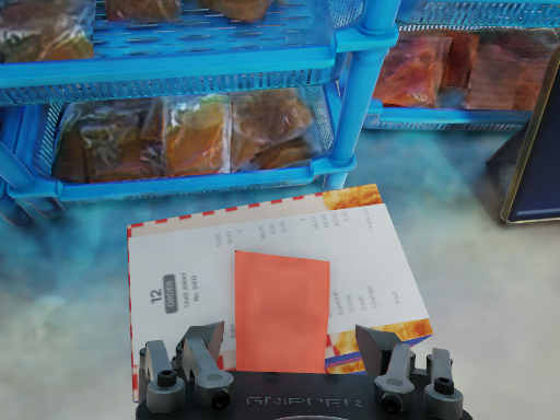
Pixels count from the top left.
How far away from the viewer does the blue plastic rack at x=311, y=49 sit?
Around 25.6 centimetres
How far away from the viewer does pixel x=550, y=333 sit?
Around 35.2 centimetres
How far away from the viewer does pixel x=194, y=310 sit?
Around 24.5 centimetres
How far away from the viewer does pixel x=57, y=56 sit?
Around 28.4 centimetres
Which side of the fingers is the blue plastic rack at x=311, y=49 on, and how far over?
1.5 centimetres to the right
Which way is pixel x=57, y=56 from the fingertips, left or right, and how far?
16.2 centimetres to the left
Does pixel x=194, y=310 appear on the right-hand side relative to the gripper? Return a boolean.
False
